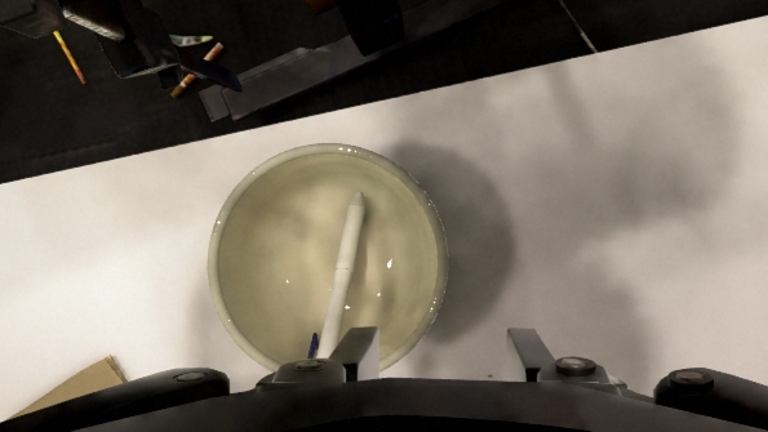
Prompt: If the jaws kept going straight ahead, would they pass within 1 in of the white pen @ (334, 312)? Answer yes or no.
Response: no

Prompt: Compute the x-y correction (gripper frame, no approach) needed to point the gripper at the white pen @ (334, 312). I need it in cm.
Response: It's 6 cm left and 2 cm down in the gripper's frame.

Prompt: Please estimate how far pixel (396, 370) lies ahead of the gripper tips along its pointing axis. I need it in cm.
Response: Still 25 cm.

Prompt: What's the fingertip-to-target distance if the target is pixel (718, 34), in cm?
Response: It measures 33 cm.

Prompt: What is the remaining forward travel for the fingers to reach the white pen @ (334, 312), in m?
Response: Roughly 0.19 m.

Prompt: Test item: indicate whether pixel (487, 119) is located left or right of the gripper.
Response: Right, that's it.

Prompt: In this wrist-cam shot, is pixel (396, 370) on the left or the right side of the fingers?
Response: I'm going with left.

